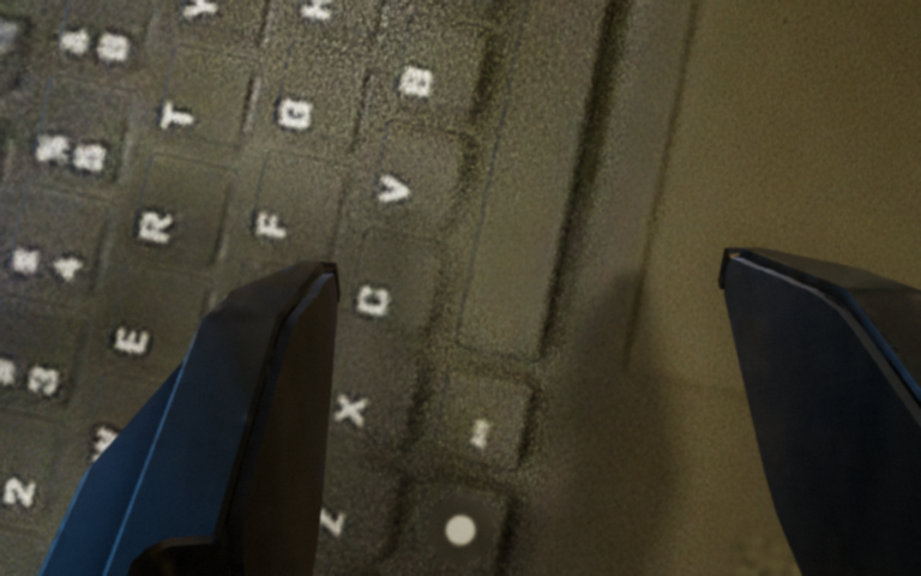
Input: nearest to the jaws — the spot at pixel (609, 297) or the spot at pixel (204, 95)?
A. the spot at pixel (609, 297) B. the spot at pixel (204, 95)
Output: A
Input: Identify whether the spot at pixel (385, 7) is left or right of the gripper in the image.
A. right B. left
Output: B
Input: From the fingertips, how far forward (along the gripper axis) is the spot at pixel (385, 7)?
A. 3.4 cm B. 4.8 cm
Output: B
